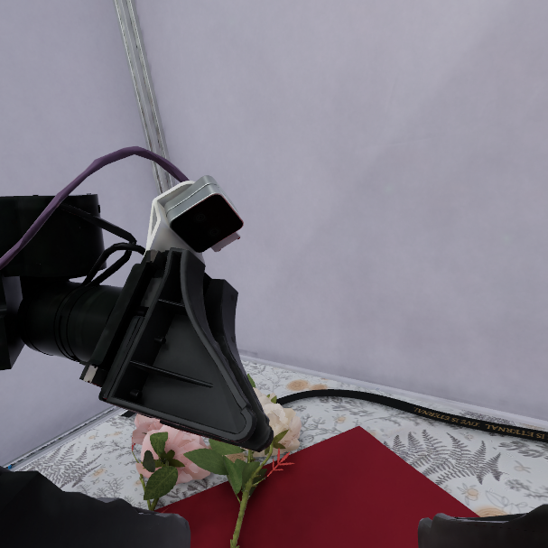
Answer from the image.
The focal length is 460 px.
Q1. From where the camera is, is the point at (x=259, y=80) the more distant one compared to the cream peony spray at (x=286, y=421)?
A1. yep

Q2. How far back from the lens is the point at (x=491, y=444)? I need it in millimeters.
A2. 560 millimeters

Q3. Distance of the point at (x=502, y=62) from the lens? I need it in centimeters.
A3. 51.8 centimeters

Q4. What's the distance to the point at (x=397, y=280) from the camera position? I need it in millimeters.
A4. 687 millimeters

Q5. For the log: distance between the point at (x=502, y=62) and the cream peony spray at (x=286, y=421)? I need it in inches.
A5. 19.8 inches

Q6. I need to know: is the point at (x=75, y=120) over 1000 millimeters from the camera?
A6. nope

